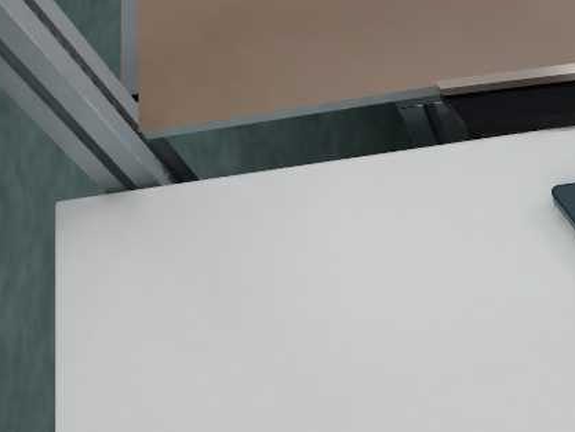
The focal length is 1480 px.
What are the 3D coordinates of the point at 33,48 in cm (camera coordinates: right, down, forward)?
(-13.6, -9.0, 80.2)

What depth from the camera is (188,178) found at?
1.050m

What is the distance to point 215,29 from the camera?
96.3 cm

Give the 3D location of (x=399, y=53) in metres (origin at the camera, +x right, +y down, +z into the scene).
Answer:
(0.069, -0.101, 0.925)

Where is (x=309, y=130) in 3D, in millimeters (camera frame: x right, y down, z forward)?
(26, -101, 1758)

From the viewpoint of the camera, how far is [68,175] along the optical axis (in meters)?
1.817

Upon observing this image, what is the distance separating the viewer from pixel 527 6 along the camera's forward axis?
914 mm

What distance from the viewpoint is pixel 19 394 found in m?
1.731

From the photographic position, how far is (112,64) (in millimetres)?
1857

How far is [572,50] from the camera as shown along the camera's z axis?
2.942ft

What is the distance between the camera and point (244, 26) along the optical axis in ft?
3.144

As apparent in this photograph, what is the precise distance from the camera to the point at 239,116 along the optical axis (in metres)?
0.939
